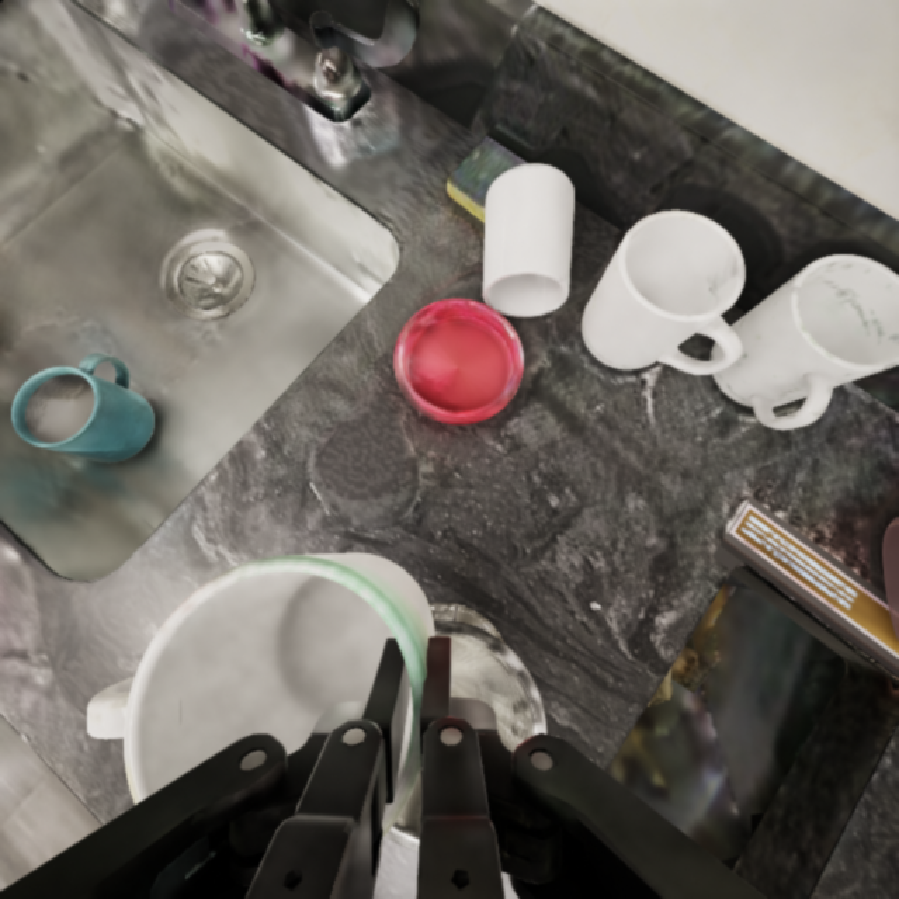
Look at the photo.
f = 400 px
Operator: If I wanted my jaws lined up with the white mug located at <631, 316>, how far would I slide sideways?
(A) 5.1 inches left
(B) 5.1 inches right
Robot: (B) 5.1 inches right
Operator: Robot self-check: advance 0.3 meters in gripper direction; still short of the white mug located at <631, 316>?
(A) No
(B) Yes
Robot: (A) No
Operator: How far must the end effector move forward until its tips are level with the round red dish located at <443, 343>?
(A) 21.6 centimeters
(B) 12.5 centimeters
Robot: (A) 21.6 centimeters
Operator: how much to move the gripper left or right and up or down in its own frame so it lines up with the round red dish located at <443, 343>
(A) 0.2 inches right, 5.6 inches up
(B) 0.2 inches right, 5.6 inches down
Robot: (A) 0.2 inches right, 5.6 inches up
